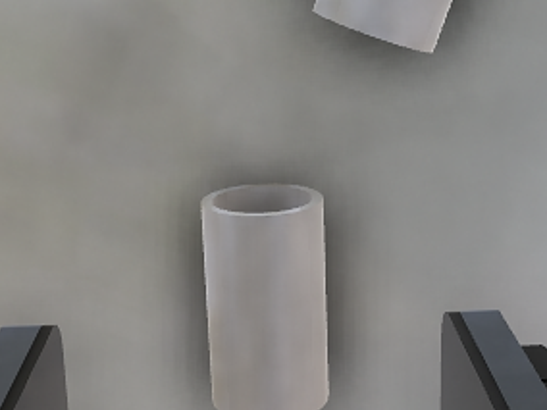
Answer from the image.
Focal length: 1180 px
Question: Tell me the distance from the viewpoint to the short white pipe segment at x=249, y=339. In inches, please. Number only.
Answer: 7

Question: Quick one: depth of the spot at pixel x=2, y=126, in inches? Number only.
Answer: 8

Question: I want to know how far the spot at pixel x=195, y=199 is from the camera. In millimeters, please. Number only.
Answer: 195

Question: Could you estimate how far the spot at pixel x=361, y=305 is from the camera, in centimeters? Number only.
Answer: 20

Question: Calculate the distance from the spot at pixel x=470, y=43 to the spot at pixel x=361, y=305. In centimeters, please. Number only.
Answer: 5

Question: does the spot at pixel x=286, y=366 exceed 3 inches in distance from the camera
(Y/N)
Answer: Y

